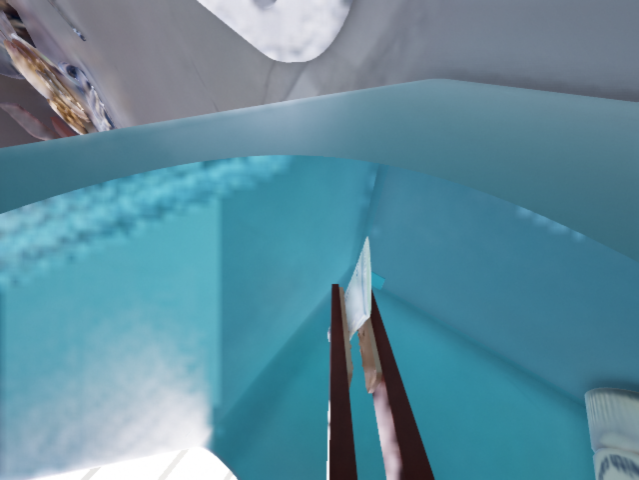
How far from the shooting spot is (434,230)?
0.128m

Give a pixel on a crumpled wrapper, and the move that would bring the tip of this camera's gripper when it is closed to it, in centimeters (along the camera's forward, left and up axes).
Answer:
(105, 120), offset (25.5, 40.2, 24.7)

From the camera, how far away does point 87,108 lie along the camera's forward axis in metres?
0.368

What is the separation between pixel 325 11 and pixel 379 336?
13.4 cm

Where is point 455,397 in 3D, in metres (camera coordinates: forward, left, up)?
(0.151, -0.102, -0.117)

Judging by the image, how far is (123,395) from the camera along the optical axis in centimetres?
6.1

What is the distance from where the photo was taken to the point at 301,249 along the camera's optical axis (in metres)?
0.104

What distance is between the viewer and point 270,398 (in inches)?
5.99

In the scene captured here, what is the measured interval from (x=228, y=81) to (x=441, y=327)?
26.9cm

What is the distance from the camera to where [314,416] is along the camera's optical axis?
0.483 ft

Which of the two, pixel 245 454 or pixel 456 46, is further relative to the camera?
pixel 245 454

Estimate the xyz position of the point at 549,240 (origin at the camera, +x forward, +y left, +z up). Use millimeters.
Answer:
(96, -109, 0)

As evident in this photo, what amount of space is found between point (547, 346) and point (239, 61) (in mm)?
280

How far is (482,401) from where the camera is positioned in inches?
5.84

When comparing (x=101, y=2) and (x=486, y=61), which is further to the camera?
(x=101, y=2)

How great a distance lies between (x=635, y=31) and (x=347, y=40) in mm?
93

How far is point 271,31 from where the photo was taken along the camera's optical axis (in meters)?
0.096

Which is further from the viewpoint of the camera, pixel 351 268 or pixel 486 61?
pixel 351 268

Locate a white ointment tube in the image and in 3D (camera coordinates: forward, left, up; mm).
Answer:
[360,289], at (71, -15, -17)
